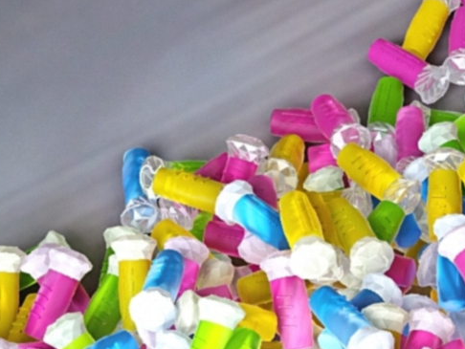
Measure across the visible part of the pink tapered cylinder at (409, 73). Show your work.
Physical span ≈ 5.7 cm
Edge pixels: (368, 54), (446, 90)
Span in the image = sqrt((446 - 368)^2 + (90 - 54)^2) = 86 px
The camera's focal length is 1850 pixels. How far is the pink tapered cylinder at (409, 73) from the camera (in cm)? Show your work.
Depth = focal length * physical span / span in the image = 1850 * 5.7 / 86 = 122.6 cm
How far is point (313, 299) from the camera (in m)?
0.983
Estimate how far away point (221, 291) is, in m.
1.024
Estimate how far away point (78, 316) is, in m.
1.038
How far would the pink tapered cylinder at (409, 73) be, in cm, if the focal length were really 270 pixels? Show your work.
Depth = focal length * physical span / span in the image = 270 * 5.7 / 86 = 17.9 cm
